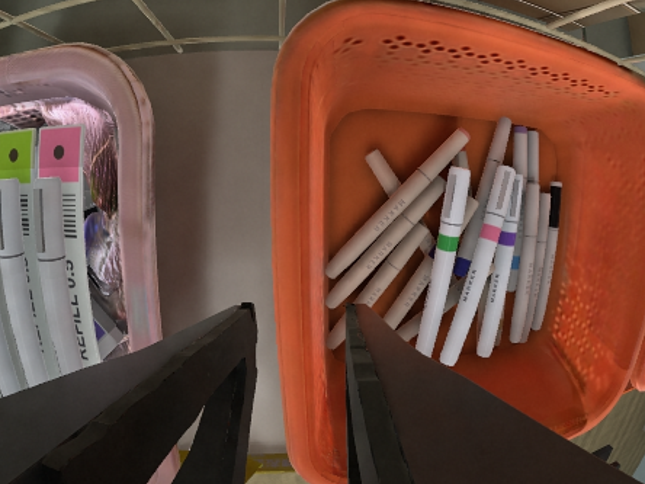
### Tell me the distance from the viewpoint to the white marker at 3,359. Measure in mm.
128 mm

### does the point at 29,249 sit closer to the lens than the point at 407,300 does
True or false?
true

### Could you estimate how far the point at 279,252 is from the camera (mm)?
137 mm

